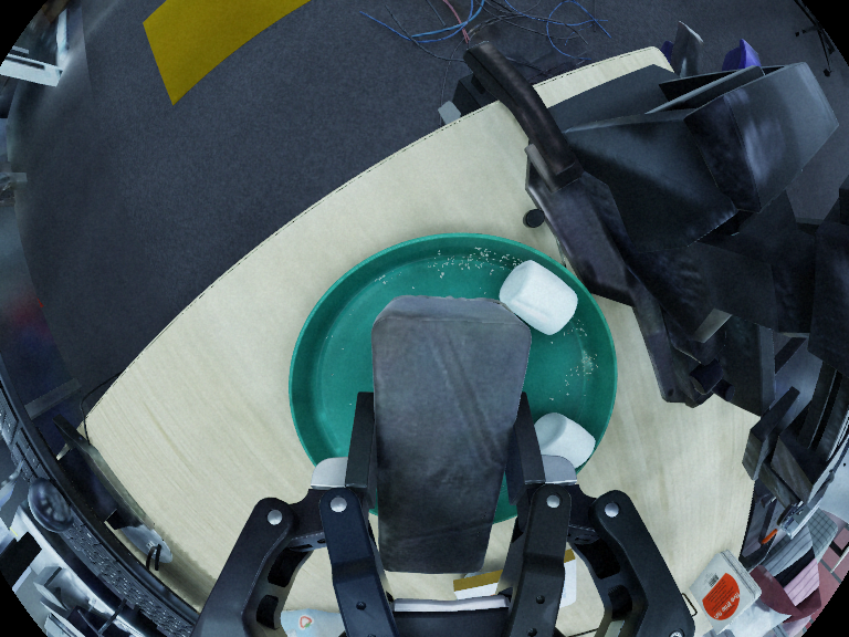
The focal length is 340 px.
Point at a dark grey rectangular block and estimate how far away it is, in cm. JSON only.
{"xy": [425, 379], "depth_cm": 10.2}
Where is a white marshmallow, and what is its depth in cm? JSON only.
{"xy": [542, 298], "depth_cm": 14.7}
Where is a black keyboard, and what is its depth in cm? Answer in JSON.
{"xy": [166, 601], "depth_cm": 18.6}
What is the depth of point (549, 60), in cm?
77.0
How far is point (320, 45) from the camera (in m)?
0.760
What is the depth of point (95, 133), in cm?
77.4
